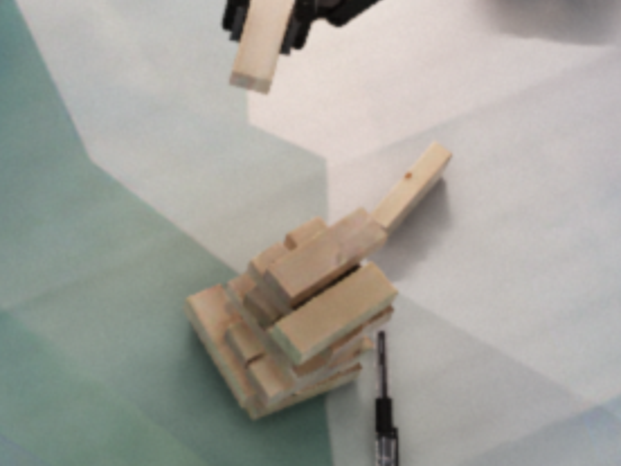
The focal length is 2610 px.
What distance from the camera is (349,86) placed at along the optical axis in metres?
1.723

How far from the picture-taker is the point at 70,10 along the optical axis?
1711mm

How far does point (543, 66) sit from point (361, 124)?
13.9 cm

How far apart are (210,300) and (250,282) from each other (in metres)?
0.036

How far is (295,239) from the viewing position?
1.551 m

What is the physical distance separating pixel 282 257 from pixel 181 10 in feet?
0.878

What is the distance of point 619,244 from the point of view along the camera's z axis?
170.2 centimetres

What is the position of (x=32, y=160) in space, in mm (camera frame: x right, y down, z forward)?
(-176, -46, 1648)

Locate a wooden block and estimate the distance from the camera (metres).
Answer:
(433, 169), 1.671 metres

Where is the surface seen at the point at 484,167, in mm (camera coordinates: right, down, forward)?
(113, -42, 1711)

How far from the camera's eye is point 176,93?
169.4 cm

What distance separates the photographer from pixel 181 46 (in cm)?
171.3

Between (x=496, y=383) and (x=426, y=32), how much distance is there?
26.2 cm

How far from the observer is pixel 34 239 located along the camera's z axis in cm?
162.0

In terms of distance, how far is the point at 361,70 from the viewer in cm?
173.1
